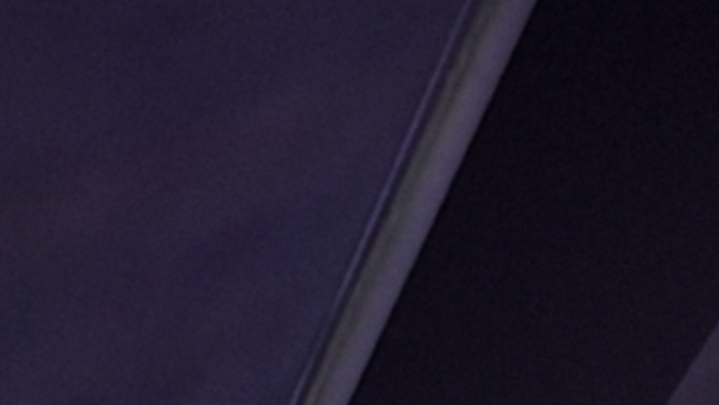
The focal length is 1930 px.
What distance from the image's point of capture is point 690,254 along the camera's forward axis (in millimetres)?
2634

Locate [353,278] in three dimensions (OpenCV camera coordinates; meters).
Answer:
(-0.007, 0.080, 2.054)

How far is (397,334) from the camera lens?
2100 mm

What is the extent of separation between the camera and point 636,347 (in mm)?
2753

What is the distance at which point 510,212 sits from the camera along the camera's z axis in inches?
82.25

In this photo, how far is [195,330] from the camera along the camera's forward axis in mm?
1878

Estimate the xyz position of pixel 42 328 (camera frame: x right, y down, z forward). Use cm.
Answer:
(-27.5, 10.9, 166.8)

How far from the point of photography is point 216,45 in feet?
5.12

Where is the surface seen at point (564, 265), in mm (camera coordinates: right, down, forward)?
(243, 75, 2320)

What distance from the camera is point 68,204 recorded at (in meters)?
1.56

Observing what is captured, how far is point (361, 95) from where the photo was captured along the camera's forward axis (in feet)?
5.88

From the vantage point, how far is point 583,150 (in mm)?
2113

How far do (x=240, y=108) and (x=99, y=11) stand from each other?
10.16 inches
